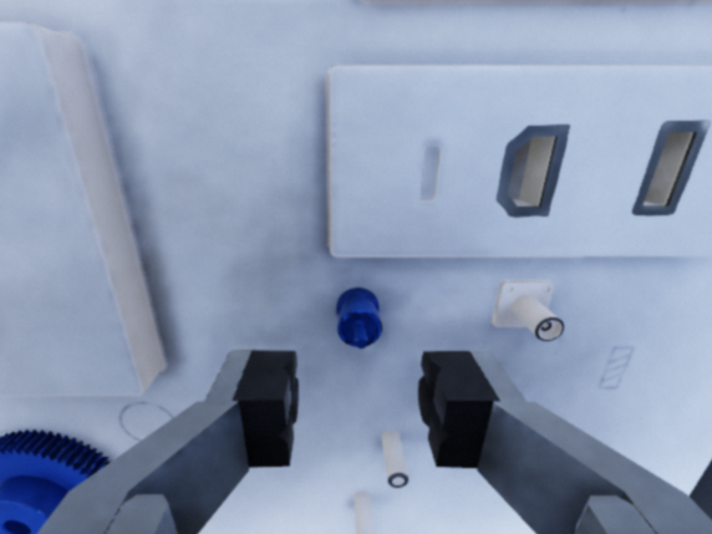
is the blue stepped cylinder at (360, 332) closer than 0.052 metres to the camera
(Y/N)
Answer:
N
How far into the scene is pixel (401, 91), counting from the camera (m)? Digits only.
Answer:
0.080
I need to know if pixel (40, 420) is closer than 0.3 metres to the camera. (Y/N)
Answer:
Y
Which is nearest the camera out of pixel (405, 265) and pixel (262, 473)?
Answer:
pixel (405, 265)
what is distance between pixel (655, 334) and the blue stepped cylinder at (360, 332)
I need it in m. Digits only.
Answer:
0.111
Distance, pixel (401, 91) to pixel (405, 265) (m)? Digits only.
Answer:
0.051
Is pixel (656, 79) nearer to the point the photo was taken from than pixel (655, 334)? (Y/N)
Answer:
Y
